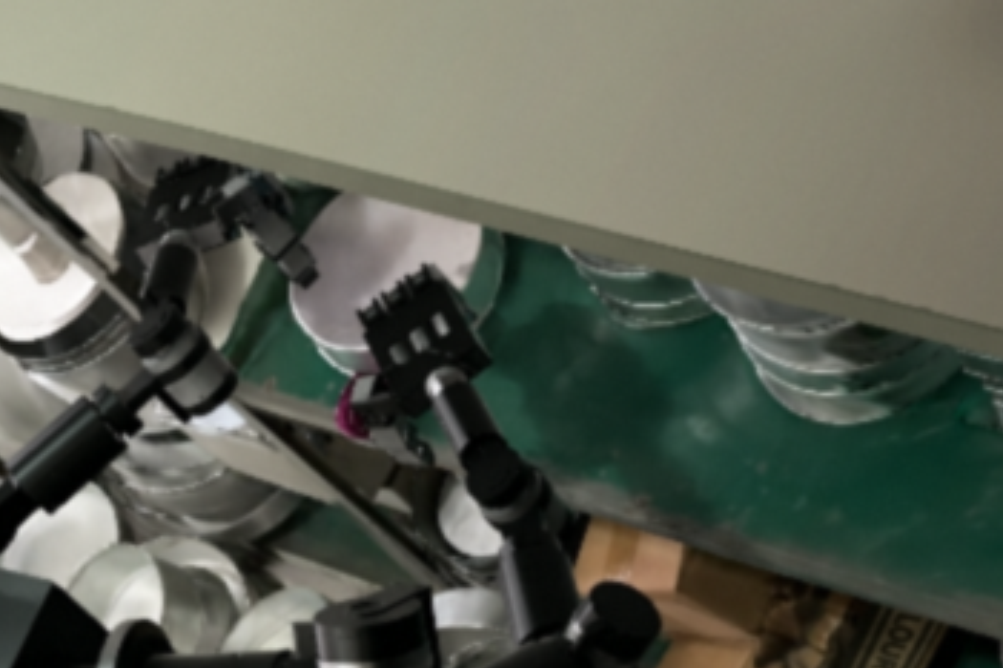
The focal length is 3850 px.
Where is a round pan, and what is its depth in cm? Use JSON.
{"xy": [829, 345], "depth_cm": 377.4}
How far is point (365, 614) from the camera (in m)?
3.24
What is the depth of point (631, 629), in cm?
348.1
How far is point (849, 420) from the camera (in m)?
3.90
